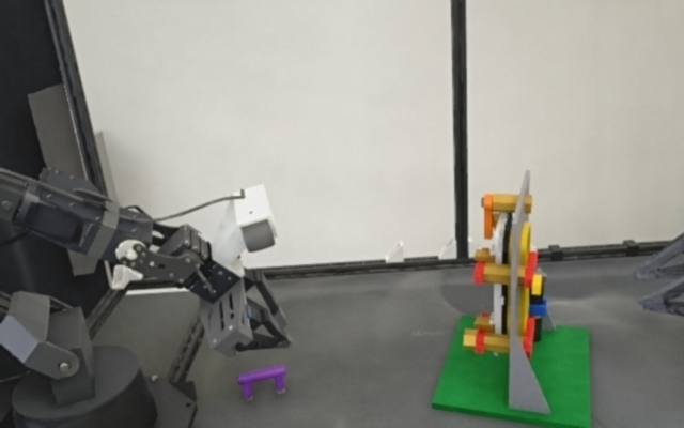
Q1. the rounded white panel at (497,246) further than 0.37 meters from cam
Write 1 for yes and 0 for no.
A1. 1

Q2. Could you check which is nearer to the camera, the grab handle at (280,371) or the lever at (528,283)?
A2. The lever, it seems.

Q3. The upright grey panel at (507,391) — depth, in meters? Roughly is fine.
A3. I'd estimate 0.71 meters.

